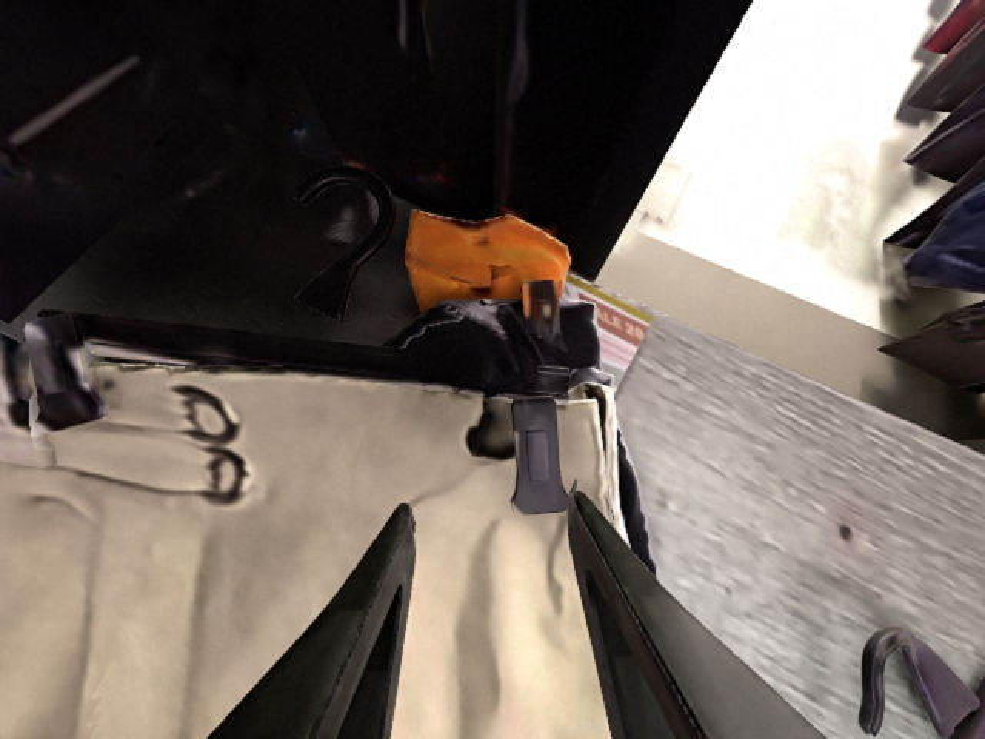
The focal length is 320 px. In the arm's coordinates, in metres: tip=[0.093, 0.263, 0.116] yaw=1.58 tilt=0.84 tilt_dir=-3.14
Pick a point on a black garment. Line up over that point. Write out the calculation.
Black garment: at (499, 364)
Going straight down, the gripper lands at: (490, 489)
Error right in the picture ≈ 0.007 m
Error up in the picture ≈ 0.065 m
Picture right, in the arm's axes = (cos(yaw), sin(yaw)) = (cos(1.58), sin(1.58)) = (-0.009, 1.000)
Picture up, in the arm's axes = (-sin(yaw), cos(yaw)) = (-1.000, -0.009)
Move = error right · picture right + error up · picture up = 0.007 · (-0.009, 1.000) + 0.065 · (-1.000, -0.009) = (-0.065, 0.006) m
Target = tip + move = (0.093, 0.263) + (-0.065, 0.006) = (0.028, 0.269) m
Length of the move = √((-0.065)² + 0.006²) = 0.065 m
Lined up already (within 0.02 m)? 0.065 ≥ 0.02, so no
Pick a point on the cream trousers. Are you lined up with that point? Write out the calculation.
Cream trousers: at (610, 431)
Going straight down, the gripper lands at: (490, 489)
Error right in the picture ≈ 0.070 m
Error up in the picture ≈ 0.030 m
Picture right, in the arm's axes = (cos(yaw), sin(yaw)) = (cos(1.58), sin(1.58)) = (-0.009, 1.000)
Picture up, in the arm's axes = (-sin(yaw), cos(yaw)) = (-1.000, -0.009)
Move = error right · picture right + error up · picture up = 0.070 · (-0.009, 1.000) + 0.030 · (-1.000, -0.009) = (-0.031, 0.070) m
Target = tip + move = (0.093, 0.263) + (-0.031, 0.070) = (0.062, 0.333) m
Length of the move = √((-0.031)² + 0.070²) = 0.077 m
Lined up (within 0.02 m)? 0.077 ≥ 0.02, so no
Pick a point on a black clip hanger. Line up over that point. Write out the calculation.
Black clip hanger: at (51, 356)
Going straight down, the gripper lands at: (490, 489)
Error right in the picture ≈ -0.213 m
Error up in the picture ≈ 0.073 m
Picture right, in the arm's axes = (cos(yaw), sin(yaw)) = (cos(1.58), sin(1.58)) = (-0.009, 1.000)
Picture up, in the arm's axes = (-sin(yaw), cos(yaw)) = (-1.000, -0.009)
Move = error right · picture right + error up · picture up = -0.213 · (-0.009, 1.000) + 0.073 · (-1.000, -0.009) = (-0.071, -0.214) m
Target = tip + move = (0.093, 0.263) + (-0.071, -0.214) = (0.022, 0.049) m
Length of the move = √((-0.071)² + (-0.214)²) = 0.225 m
Lined up already (within 0.02 m)? 0.225 ≥ 0.02, so no
